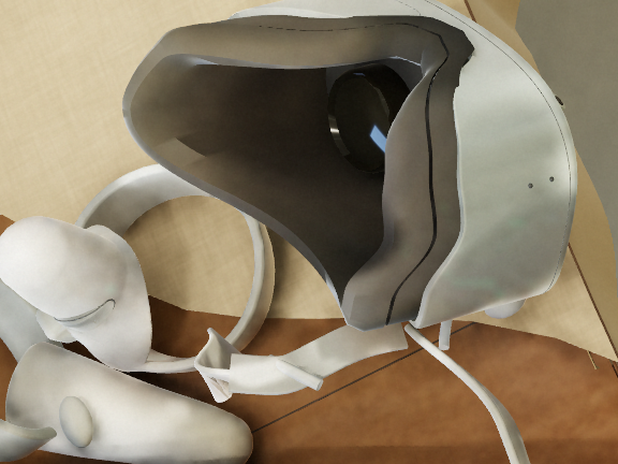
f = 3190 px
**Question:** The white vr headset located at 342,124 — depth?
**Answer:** 4.5 feet

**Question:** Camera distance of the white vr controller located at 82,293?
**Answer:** 4.4 feet

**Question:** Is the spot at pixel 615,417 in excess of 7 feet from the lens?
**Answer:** No

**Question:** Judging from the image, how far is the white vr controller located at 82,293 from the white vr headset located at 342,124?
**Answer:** 0.4 feet

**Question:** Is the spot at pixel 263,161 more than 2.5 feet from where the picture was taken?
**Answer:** Yes

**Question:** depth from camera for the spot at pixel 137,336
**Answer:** 4.5 feet

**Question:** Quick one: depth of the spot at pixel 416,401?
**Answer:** 4.5 feet

